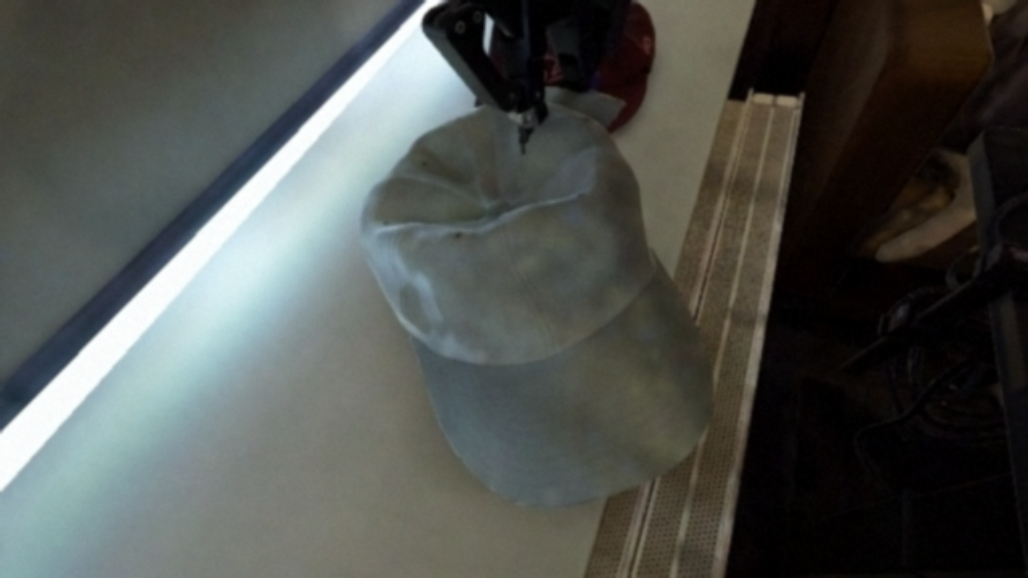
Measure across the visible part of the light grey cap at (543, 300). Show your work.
True size ≈ 16.7 cm
Edges: (412, 344), (659, 263)
Size in pixels = √((659 − 412)² + (344 − 263)²) = 260 px
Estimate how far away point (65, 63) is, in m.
0.29
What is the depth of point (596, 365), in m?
0.23
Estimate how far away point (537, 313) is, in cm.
24.0
